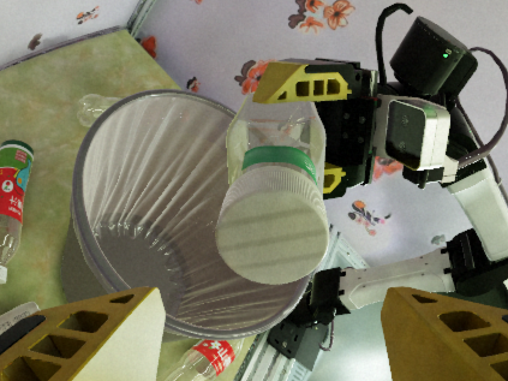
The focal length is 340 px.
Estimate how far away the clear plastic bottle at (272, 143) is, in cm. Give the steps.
Actual size: about 4.9 cm
Endpoints: (226, 140), (325, 148)
Apparent size = sqrt((325 - 226)^2 + (148 - 140)^2) = 99 px
Depth = focal length * actual size / apparent size = 340 * 4.9 / 99 = 16.8 cm
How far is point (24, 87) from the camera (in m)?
0.472
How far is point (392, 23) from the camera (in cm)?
60.8
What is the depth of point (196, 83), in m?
0.827
